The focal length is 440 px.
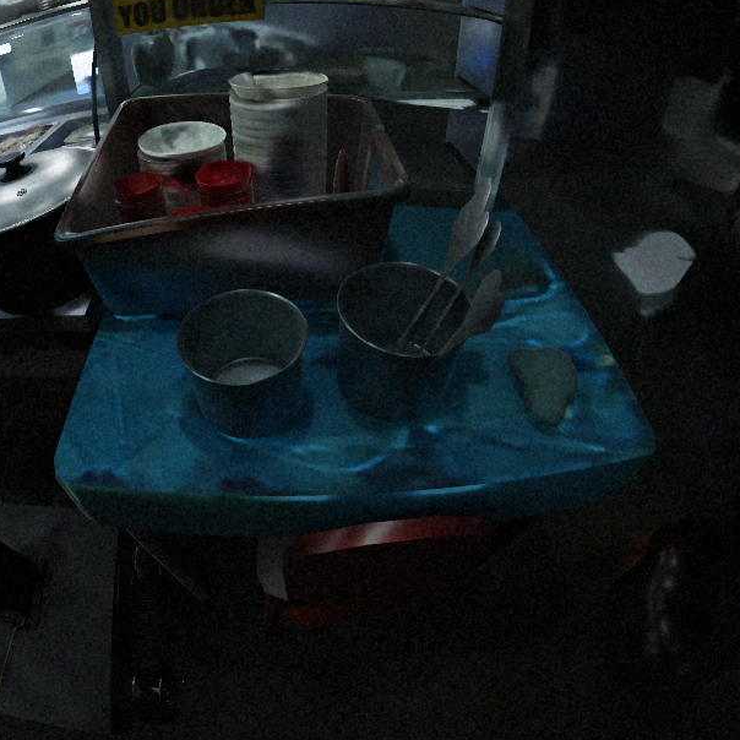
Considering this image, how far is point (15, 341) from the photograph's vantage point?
110.8 centimetres

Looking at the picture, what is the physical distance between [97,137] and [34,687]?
4.002ft

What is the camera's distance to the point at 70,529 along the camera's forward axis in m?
0.854

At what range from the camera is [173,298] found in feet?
1.918

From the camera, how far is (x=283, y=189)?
0.637m

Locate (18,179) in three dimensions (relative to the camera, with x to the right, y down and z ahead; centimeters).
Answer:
(-56.9, -30.6, 51.2)

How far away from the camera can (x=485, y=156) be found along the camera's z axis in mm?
801

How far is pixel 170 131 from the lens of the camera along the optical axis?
63.6 centimetres

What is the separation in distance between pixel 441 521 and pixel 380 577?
175mm

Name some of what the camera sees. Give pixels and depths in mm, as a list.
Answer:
- small steel lid (28, 181): 508 mm
- dark red seat (407, 544): 455 mm

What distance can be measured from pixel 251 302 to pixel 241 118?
0.299 m

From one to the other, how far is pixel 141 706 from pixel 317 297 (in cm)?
97.6

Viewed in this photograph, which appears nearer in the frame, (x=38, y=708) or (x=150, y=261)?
(x=150, y=261)

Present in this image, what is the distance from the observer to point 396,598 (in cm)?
73.4

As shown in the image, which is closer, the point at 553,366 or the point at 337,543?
the point at 337,543

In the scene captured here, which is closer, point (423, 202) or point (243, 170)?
point (243, 170)

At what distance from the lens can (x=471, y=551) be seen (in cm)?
53.1

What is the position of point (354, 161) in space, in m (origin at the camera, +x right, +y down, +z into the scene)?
(-0.019, -0.384, 0.757)
